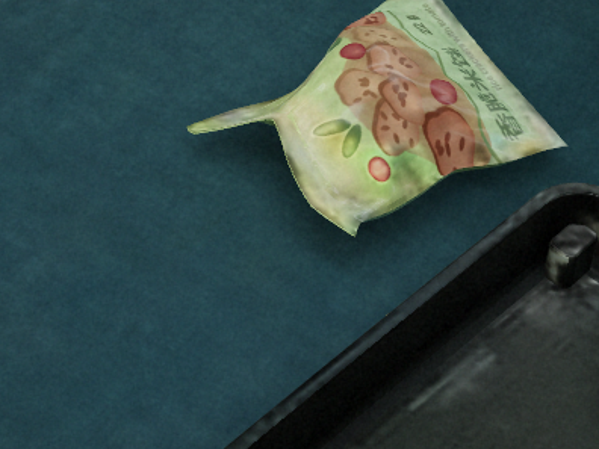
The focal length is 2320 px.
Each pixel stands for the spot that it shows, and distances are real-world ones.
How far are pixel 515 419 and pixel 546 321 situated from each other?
43mm

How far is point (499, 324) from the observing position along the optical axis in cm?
77.2

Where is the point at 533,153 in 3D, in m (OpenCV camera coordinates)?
(0.081, -0.025, 0.805)

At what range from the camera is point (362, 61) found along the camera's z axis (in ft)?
2.613

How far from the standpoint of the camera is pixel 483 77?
0.824 meters

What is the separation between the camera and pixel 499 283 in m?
0.776

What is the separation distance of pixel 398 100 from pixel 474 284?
74 millimetres

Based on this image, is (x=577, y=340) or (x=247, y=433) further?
(x=577, y=340)

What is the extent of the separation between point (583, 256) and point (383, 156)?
75 mm

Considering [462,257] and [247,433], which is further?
[462,257]

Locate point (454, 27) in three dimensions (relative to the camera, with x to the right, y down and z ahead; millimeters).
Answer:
(56, -71, 840)

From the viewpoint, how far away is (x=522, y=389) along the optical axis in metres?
0.754

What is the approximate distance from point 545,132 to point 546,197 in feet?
0.167

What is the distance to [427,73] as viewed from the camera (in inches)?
31.68

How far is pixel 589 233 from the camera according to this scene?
77.8cm

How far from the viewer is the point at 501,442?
74.0 cm
